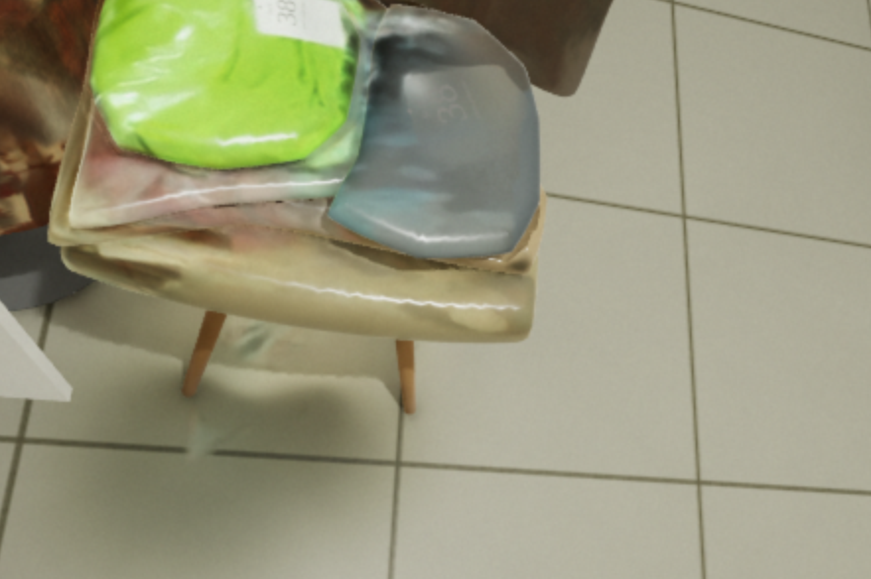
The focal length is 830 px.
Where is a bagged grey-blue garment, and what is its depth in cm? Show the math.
Position in the image: (475, 99)
Edges: (364, 117), (539, 164)
Size in pixels = √((539 - 364)² + (164 - 117)²) = 181 px
True size ≈ 14.8 cm
Depth = focal length · true size / size in pixels = 830 · 14.8 / 181 = 67.9 cm
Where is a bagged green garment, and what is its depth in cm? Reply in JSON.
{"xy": [219, 71], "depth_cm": 61.4}
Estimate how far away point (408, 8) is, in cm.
71.3
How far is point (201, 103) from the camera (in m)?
0.602
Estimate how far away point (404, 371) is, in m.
1.080
